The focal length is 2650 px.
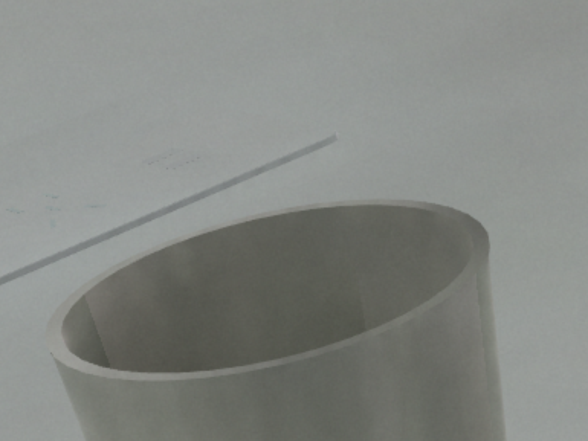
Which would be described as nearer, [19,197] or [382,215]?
[382,215]

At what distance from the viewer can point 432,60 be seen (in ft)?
2.640

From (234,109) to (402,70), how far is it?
52mm

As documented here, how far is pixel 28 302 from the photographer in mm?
674

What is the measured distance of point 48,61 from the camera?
35.73 inches

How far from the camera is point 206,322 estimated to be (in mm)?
432

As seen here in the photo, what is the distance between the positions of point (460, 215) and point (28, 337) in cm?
25.7

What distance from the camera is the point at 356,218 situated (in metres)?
0.427

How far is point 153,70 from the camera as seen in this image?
2.839 feet

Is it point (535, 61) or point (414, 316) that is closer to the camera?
point (414, 316)

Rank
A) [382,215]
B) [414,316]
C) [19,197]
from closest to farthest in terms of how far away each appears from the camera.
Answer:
[414,316]
[382,215]
[19,197]

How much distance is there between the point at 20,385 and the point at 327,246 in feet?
0.669

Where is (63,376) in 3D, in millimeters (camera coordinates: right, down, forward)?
(-34, 23, 393)

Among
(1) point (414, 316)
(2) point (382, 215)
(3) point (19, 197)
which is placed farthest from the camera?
(3) point (19, 197)

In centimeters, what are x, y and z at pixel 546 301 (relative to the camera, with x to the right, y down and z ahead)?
(5.7, 1.8, 59.6)

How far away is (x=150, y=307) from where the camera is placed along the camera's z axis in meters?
0.427

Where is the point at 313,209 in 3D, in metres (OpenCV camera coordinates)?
(0.003, -0.002, 0.430)

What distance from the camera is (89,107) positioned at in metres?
0.840

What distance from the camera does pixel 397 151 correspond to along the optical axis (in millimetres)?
726

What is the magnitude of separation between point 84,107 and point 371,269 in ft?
1.383

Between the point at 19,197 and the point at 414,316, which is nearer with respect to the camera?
the point at 414,316

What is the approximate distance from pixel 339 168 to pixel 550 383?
0.182 meters

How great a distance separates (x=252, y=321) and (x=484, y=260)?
5.8 cm
